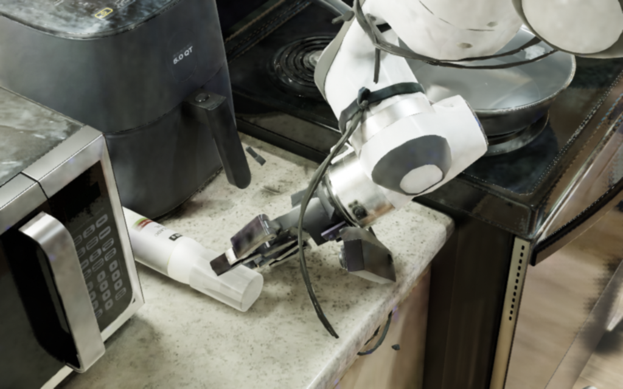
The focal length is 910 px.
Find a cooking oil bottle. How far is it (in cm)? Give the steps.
Location: (180, 257)
Edge pixels: (176, 280), (195, 241)
Size in pixels = √((195 - 176)² + (280 - 241)²) = 43 px
True size ≈ 5.3 cm
Depth = focal length · true size / size in pixels = 910 · 5.3 / 43 = 112.2 cm
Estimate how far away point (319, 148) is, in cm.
129.6
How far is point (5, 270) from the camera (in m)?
0.854
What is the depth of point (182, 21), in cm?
111.1
